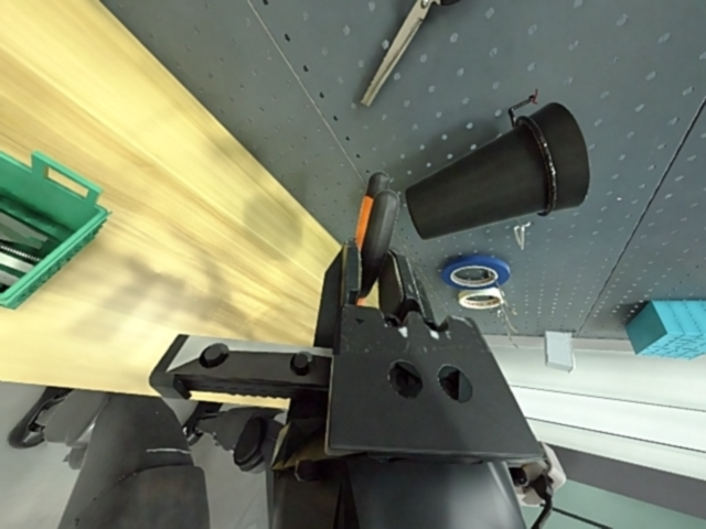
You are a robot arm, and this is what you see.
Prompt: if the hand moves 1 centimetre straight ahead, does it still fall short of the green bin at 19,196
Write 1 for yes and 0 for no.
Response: 1

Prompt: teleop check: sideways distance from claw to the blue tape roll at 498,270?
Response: 25.4 centimetres right.

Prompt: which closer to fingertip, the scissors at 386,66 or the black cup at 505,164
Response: The black cup.

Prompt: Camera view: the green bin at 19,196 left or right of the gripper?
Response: Left.

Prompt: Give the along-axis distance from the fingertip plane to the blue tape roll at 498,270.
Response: 17.7 centimetres.

